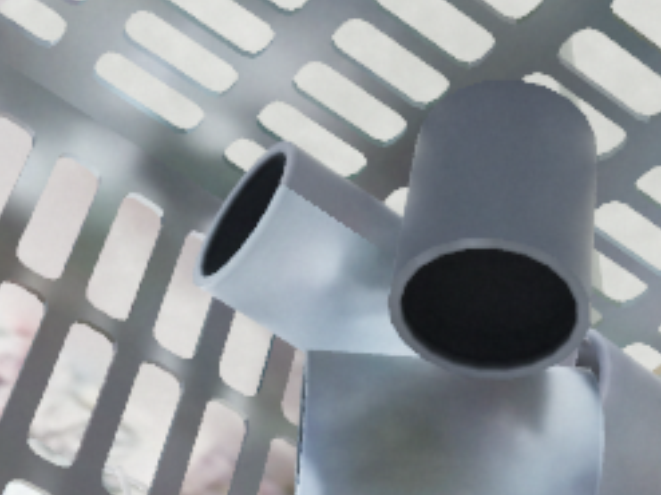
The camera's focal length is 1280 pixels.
> what is distance of the fitting near column 453, row 461 to the camera
Give it in centimeters. Use a full sentence.
From the lens, the fitting near column 453, row 461 is about 28.1 cm away.
> What's the distance to point column 68, row 9 from the camera position, in centimeters? Use a full sentence.
As far as I can tell, point column 68, row 9 is 30.4 cm from the camera.
> For this image, determine the depth of point column 582, row 327. Give it in centimeters. Use a full sentence.
Relative to the camera, point column 582, row 327 sits at a depth of 27.4 cm.
> Estimate how far the fitting near column 453, row 461 lies from point column 410, row 156 in the physical scene. Give it in centimeters. Use a full sentence.
The distance of point column 410, row 156 from the fitting near column 453, row 461 is about 8.0 cm.
> how far between point column 469, row 474 and point column 582, row 327
Give it in centimeters. Use a full sentence.
In the real scene, point column 469, row 474 and point column 582, row 327 are separated by 4.0 cm, point to point.
> depth of point column 469, row 474
Give it in centimeters. Use a full sentence.
From where the picture was taken, point column 469, row 474 is about 28.2 cm away.
> From this vantage point, how far off is point column 36, row 391, in centimeters? Use a full sentence.
Point column 36, row 391 has a depth from the camera of 27.7 cm.
> How far apart are point column 68, row 9 and point column 161, row 14 in real space, point to point, in centimeters? Use a full sentence.
The estimated distance from point column 161, row 14 to point column 68, row 9 is 2.3 cm.
